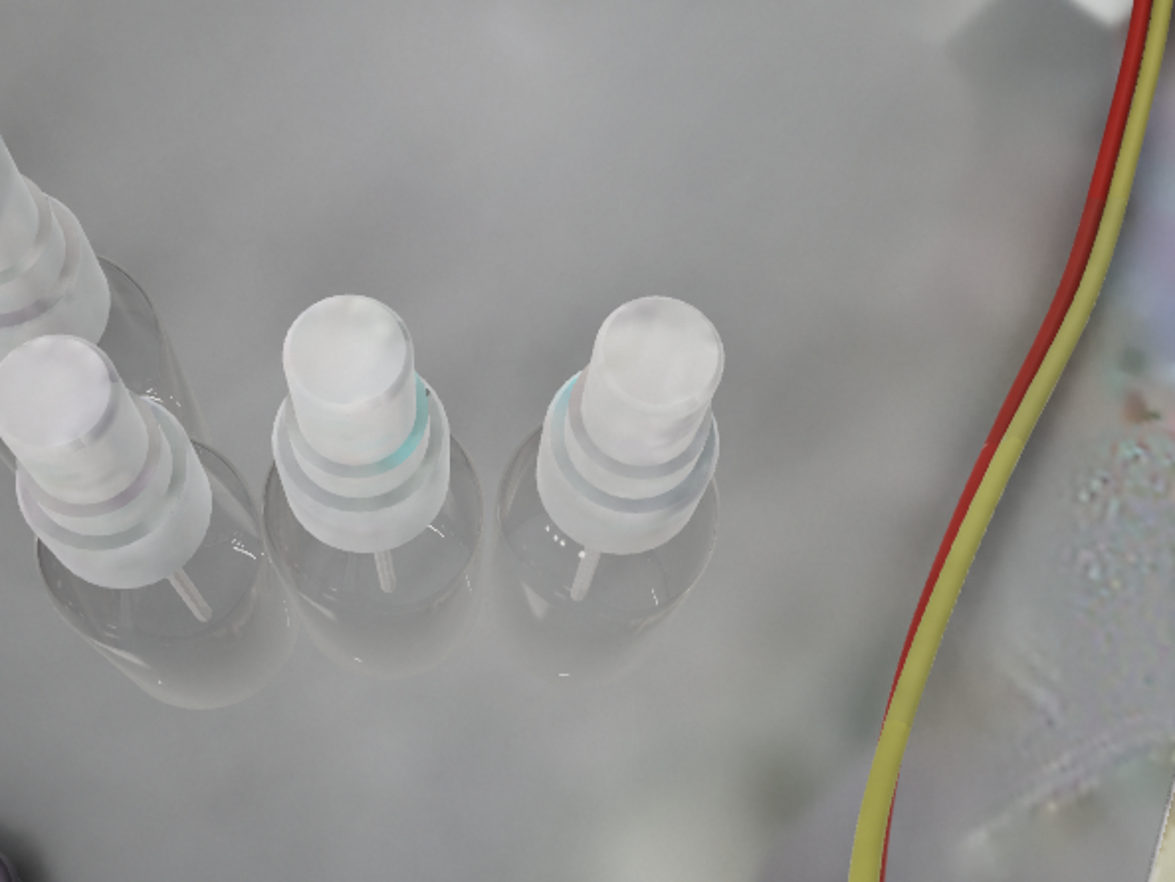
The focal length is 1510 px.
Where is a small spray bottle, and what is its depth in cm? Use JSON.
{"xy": [601, 496], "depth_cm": 17.7}
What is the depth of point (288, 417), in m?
0.171
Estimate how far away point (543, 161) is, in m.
0.282
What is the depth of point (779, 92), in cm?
28.7
